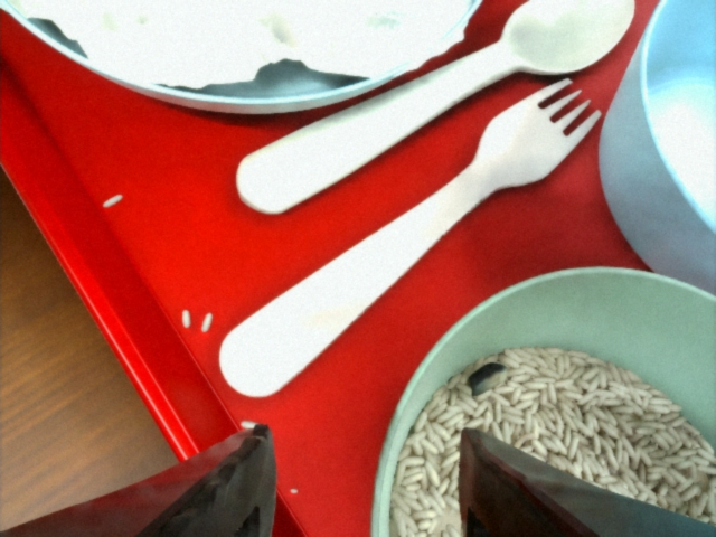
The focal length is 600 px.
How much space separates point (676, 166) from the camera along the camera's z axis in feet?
0.702

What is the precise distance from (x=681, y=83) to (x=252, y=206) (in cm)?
16.8

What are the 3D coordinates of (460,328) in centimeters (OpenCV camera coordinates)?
(2.3, 1.3, 13.4)

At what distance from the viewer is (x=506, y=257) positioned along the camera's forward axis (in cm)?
19.6

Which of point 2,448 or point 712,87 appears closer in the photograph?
point 2,448

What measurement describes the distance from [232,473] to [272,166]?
0.130 metres

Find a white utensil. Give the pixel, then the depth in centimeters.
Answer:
(520, 131), 19.8 centimeters

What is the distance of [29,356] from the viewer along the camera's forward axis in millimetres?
170

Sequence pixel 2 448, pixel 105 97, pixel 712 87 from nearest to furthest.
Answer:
1. pixel 2 448
2. pixel 105 97
3. pixel 712 87

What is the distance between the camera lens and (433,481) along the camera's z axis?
0.514 feet

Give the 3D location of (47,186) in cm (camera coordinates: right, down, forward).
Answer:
(-8.7, -2.3, 16.8)

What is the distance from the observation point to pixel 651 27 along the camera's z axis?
171 millimetres

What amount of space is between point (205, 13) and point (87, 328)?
0.327 feet

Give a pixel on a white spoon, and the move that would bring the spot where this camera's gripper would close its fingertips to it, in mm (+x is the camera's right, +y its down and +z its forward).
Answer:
(344, 150), offset (-5, -70, 93)

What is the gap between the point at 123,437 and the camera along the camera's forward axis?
0.547 feet

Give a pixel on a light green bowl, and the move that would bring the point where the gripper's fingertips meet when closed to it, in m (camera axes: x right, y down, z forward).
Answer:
[589, 300], offset (0.060, -0.024, 0.060)

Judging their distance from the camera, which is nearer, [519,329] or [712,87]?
[519,329]

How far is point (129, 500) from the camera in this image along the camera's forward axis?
5.6 cm

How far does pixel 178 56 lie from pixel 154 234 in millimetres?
54

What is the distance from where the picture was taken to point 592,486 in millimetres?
62
